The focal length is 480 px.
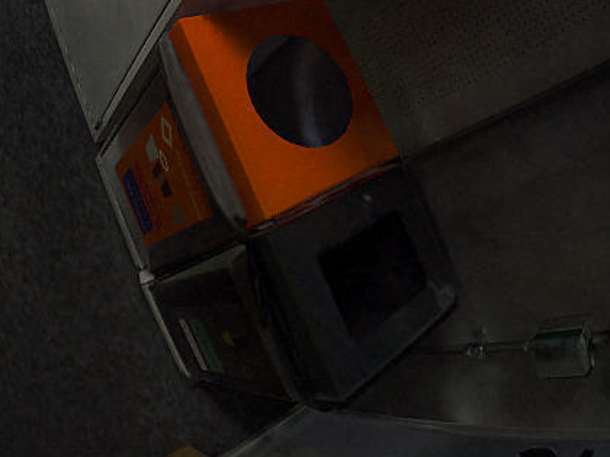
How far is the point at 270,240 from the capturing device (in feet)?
2.14

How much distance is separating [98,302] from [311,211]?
2.355ft

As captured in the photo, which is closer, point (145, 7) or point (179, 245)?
point (145, 7)

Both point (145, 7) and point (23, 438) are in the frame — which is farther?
point (23, 438)

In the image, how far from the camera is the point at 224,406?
4.211 ft

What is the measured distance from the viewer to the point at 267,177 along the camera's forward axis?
0.69m

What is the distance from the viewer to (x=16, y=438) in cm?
95.2

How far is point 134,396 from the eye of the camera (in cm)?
114.6

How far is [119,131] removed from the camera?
100.2 cm

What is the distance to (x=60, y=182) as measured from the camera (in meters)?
1.13

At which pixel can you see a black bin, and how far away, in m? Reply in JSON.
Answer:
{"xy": [308, 335], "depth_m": 0.667}

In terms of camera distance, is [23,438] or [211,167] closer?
[211,167]

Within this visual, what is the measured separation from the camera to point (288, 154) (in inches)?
28.06

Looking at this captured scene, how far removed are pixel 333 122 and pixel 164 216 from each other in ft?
1.29

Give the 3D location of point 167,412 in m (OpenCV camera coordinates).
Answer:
(-0.346, 0.499, 1.189)

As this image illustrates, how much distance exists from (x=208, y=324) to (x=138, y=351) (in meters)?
0.31

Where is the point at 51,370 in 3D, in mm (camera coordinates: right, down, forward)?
(-602, 369, 1037)

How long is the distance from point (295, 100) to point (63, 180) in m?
0.65
